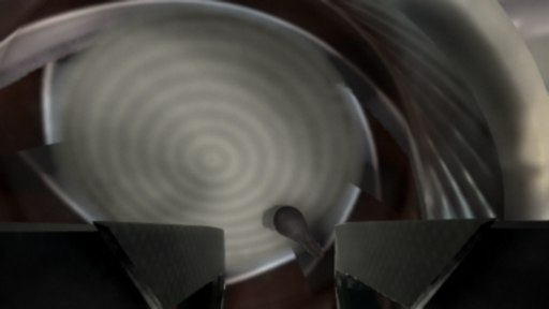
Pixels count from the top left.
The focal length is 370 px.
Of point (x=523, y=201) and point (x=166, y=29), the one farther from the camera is point (x=166, y=29).
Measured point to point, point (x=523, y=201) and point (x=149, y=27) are 11.0 cm apart.
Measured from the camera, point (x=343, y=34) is 10.2 cm away.
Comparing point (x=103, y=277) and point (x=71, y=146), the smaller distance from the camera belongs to point (x=103, y=277).
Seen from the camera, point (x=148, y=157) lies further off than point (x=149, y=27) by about 2.5 cm.
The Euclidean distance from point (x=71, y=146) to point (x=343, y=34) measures 10.5 cm.
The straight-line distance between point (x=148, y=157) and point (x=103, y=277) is 11.4 cm.
